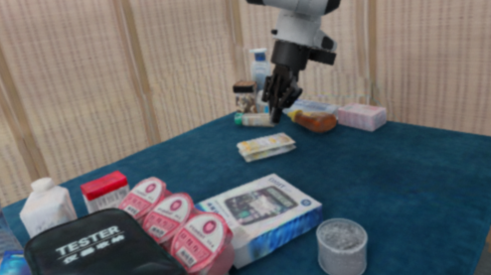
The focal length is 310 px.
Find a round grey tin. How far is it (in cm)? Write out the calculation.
Location: (348, 268)
Endpoints: (318, 260), (366, 264)
Size in pixels = sqrt((366 - 318)^2 + (264 - 260)^2) = 48 px
True size ≈ 5.6 cm
Depth = focal length * true size / size in pixels = 310 * 5.6 / 48 = 36.2 cm
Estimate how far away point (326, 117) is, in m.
0.760
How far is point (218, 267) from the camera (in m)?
0.362
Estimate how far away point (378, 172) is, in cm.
58.0
